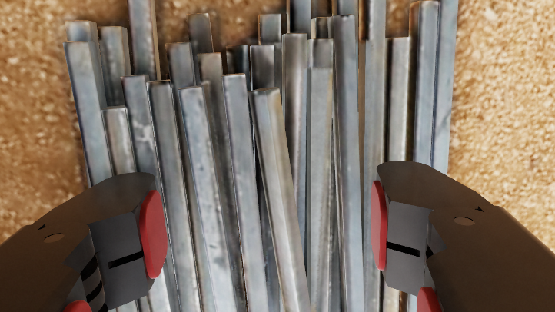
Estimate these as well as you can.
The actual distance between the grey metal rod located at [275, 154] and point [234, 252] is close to 6.5 cm.
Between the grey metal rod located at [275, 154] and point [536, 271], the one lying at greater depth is the grey metal rod located at [275, 154].
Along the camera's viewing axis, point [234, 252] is 20.9 cm out.
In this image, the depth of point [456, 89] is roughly 22.7 cm.
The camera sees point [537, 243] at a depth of 10.4 cm.
